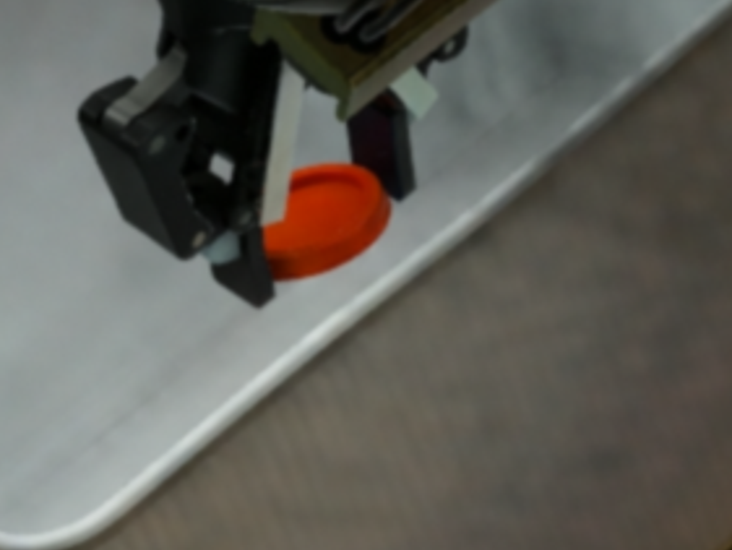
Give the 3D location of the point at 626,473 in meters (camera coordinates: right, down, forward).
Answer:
(0.074, 0.056, 1.853)

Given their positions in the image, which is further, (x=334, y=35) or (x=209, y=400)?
(x=209, y=400)

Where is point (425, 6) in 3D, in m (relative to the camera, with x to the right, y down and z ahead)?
(0.017, -0.075, 1.811)

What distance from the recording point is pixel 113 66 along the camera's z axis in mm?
2041

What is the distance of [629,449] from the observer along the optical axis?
185.1cm

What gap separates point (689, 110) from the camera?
183.0 centimetres

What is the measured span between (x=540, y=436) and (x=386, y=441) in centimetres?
5.6

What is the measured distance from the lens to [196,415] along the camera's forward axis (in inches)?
80.53

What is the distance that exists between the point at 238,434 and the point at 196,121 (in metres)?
0.207

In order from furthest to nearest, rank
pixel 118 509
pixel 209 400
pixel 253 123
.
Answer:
pixel 209 400 > pixel 253 123 > pixel 118 509

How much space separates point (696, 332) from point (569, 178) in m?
0.076

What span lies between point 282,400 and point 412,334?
4.6 cm

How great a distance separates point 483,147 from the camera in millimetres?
2115

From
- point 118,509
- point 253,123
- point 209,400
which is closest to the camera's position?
point 118,509

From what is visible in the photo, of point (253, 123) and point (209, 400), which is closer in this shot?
point (253, 123)

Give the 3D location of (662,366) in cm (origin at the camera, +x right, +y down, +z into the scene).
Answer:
(8.4, 2.6, 185.1)

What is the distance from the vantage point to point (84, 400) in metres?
2.053

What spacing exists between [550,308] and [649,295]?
0.037m

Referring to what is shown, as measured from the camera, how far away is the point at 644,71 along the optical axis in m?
1.811

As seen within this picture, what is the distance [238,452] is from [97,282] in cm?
30.0

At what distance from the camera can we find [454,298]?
5.877 feet

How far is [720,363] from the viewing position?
6.121ft
